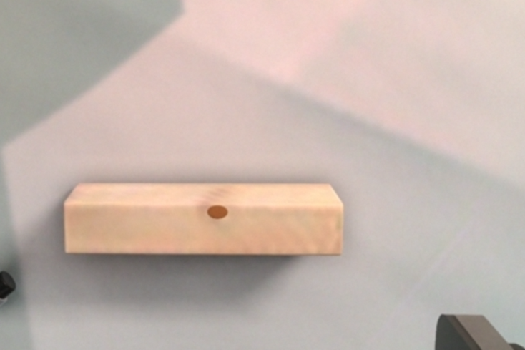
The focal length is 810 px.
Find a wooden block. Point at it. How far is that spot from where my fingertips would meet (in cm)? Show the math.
Where the fingertips would meet: pixel (197, 346), depth ≈ 15.1 cm
Wooden block: pixel (104, 229), depth ≈ 21.7 cm
Forward = object depth − fingertip depth = 21.7 − 15.1 = 6.6 cm
Right of the fingertips ≈ -2.3 cm
Down from the fingertips ≈ -1.5 cm
Distance = √(forward² + right² + down²) = √(6.6² + (-2.3)² + (-1.5)²) = 7.1 cm
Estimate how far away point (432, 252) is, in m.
0.24
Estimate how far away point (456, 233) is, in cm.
24.1
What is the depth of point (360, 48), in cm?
23.3
